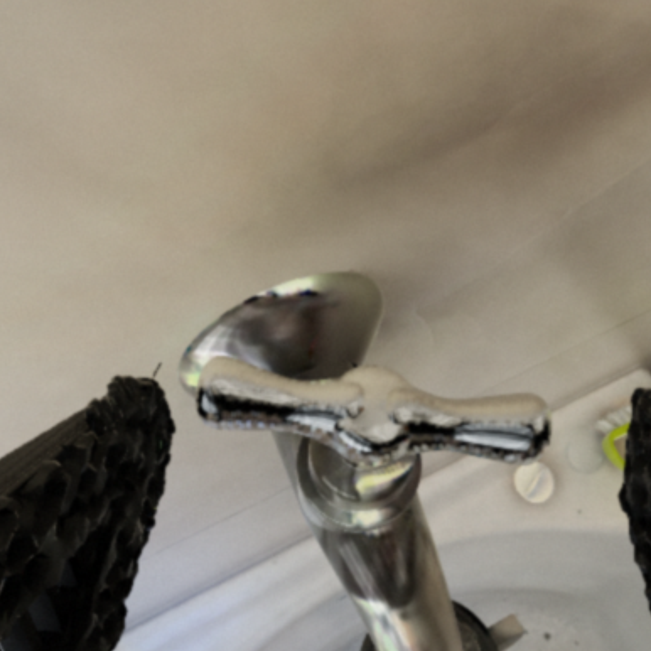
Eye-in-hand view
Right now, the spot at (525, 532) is 14.8in from the gripper tips.
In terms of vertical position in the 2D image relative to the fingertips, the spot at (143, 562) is further down.
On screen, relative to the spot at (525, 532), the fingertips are higher.
